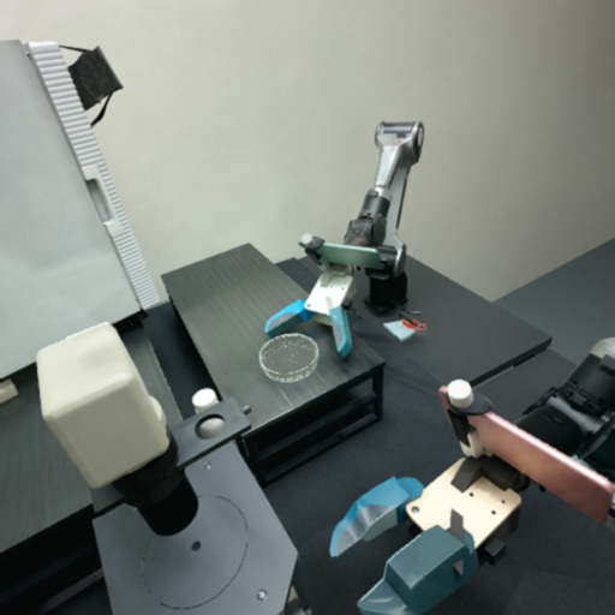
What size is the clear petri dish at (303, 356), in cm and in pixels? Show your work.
Physical size ≈ 10.1 cm
Edges: (259, 356), (318, 356)
Apparent size = 318 − 259 = 59 px
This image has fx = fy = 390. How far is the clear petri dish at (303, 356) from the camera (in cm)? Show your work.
Depth = focal length × physical size ÷ apparent size = 390 × 10.1 ÷ 59 = 66.8 cm
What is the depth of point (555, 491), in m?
0.34
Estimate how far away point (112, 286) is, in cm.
70.8
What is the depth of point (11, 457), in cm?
55.5
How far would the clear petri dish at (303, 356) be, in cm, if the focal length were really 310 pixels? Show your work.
Depth = focal length × physical size ÷ apparent size = 310 × 10.1 ÷ 59 = 53.1 cm
